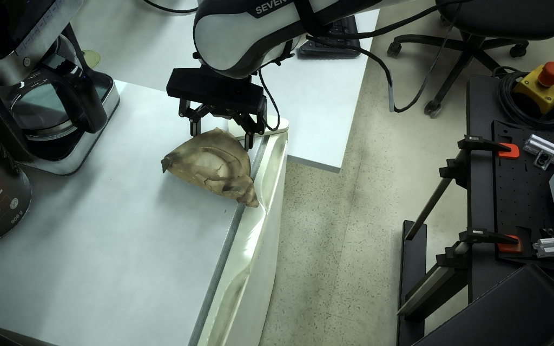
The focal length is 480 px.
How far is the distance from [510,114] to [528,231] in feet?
0.871

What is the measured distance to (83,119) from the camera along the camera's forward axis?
2.525ft

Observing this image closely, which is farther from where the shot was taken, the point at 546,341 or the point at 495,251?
the point at 495,251

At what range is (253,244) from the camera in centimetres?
76.3

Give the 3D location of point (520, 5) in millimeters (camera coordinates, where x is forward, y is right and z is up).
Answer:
(1672, 856, 590)

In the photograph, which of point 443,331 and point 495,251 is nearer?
point 443,331

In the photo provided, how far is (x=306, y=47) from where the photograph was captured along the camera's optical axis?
1153mm

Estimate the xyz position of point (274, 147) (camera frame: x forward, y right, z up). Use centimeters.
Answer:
(87.6, -0.5, 4.6)

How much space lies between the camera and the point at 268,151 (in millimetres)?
860

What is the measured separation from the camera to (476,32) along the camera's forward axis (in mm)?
1673

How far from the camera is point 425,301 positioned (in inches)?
51.57

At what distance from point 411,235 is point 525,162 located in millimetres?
400

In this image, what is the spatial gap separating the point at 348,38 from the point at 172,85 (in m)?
0.271

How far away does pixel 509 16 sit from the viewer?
164.2 centimetres

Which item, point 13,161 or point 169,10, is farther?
point 169,10

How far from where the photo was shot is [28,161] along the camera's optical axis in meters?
0.792

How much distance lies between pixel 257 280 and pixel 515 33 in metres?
1.335
